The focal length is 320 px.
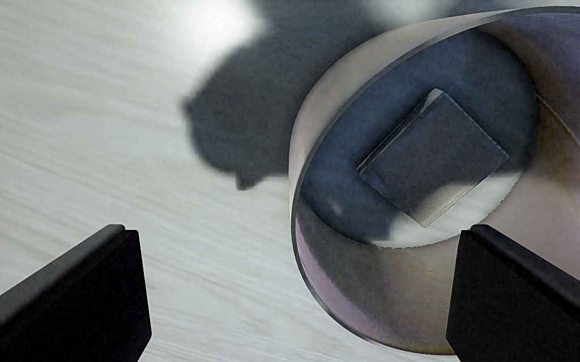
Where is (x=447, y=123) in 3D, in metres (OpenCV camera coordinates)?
(0.065, -0.024, 0.134)

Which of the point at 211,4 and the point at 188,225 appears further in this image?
the point at 188,225

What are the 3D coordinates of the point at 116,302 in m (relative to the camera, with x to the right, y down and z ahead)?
(-0.033, 0.023, 0.062)

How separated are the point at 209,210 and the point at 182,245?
27 millimetres

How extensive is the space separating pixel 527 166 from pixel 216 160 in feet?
0.481

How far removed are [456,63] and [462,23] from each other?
0.230 ft

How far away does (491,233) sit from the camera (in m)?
0.067

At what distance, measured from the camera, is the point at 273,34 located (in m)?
0.130

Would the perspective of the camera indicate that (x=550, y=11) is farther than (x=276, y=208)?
No

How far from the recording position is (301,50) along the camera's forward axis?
132mm

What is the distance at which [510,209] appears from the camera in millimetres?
156

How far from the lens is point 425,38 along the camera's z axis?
0.075 m

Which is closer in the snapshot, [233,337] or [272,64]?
[272,64]

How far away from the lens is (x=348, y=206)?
0.537 ft

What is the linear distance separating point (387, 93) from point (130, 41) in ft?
0.355

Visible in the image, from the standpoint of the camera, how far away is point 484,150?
0.139 m

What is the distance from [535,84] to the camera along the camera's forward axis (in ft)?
0.447

